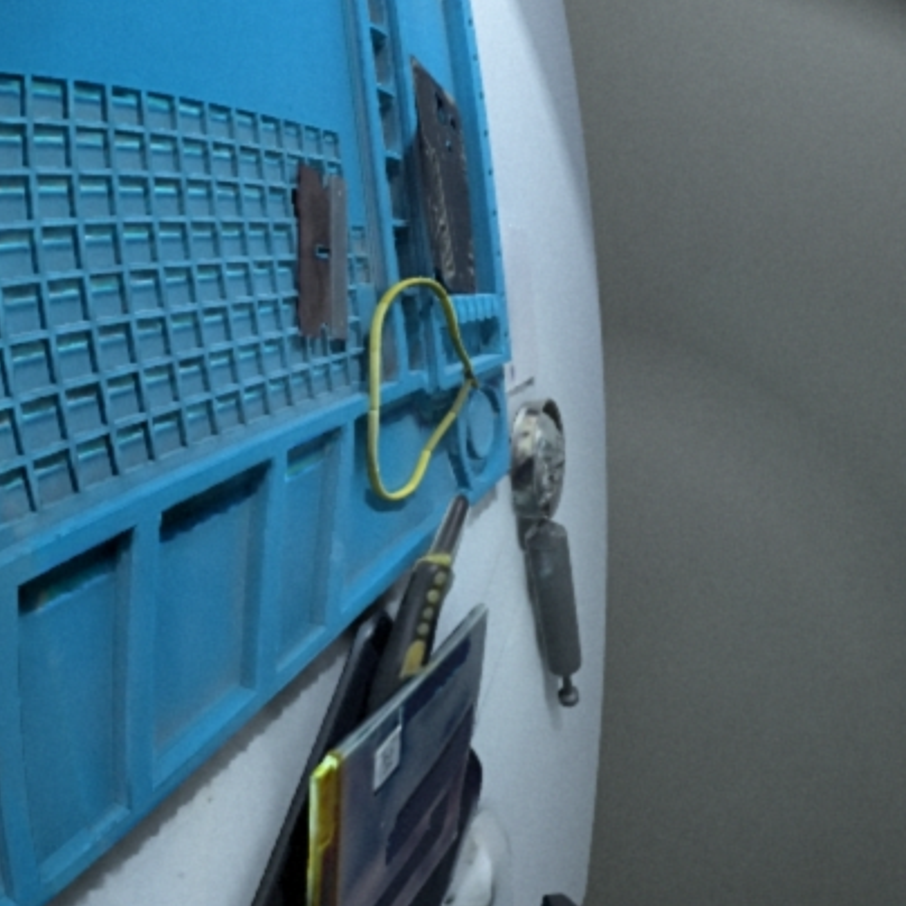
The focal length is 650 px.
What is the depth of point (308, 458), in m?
0.138
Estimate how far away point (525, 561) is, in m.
0.295
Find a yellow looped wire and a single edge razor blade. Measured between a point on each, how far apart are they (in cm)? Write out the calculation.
Yellow looped wire: at (377, 312), depth ~ 15.5 cm
Single edge razor blade: at (326, 218), depth ~ 13.8 cm
Difference across the image ~ 2.1 cm
Depth difference = 15.5 - 13.8 = 1.7 cm
Total distance = sqrt(difference across the image**2 + depth difference**2) = sqrt(2.1**2 + 1.7**2) = 2.7 cm
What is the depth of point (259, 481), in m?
0.121
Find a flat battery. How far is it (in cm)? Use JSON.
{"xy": [407, 828], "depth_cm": 16.1}
